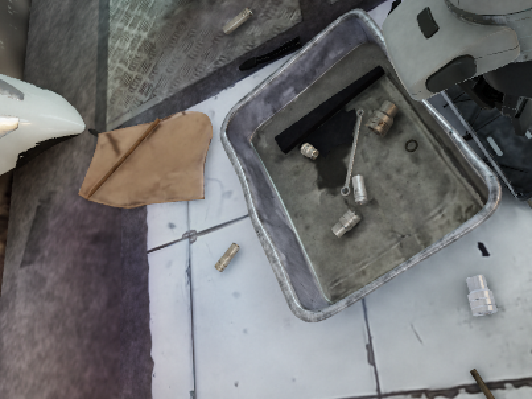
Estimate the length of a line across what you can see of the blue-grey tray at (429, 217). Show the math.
True size ≈ 30.1 cm
Edges: (259, 240), (431, 104)
Apparent size = sqrt((431 - 259)^2 + (240 - 104)^2) = 219 px
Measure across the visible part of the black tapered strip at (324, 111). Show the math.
True size ≈ 19.3 cm
Edges: (278, 147), (382, 68)
Apparent size = sqrt((382 - 278)^2 + (147 - 68)^2) = 131 px
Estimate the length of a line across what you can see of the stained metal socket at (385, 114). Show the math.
True size ≈ 4.7 cm
Edges: (373, 132), (393, 103)
Apparent size = sqrt((393 - 373)^2 + (132 - 103)^2) = 35 px
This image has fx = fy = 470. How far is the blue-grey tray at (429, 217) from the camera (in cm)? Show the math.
Distance from the camera = focal length * true size / apparent size = 470 * 30.1 / 219 = 64.6 cm
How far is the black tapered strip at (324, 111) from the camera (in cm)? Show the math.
Distance from the camera = focal length * true size / apparent size = 470 * 19.3 / 131 = 69.2 cm
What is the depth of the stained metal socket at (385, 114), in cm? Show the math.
Distance from the camera = focal length * true size / apparent size = 470 * 4.7 / 35 = 63.1 cm
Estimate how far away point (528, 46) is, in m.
0.27
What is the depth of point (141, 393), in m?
0.81
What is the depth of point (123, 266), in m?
0.92
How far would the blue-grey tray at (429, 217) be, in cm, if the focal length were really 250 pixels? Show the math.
Distance from the camera = focal length * true size / apparent size = 250 * 30.1 / 219 = 34.4 cm
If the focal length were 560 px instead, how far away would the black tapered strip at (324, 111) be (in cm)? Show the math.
Distance from the camera = focal length * true size / apparent size = 560 * 19.3 / 131 = 82.5 cm
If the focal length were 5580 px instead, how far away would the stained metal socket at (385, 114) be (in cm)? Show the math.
Distance from the camera = focal length * true size / apparent size = 5580 * 4.7 / 35 = 749.3 cm
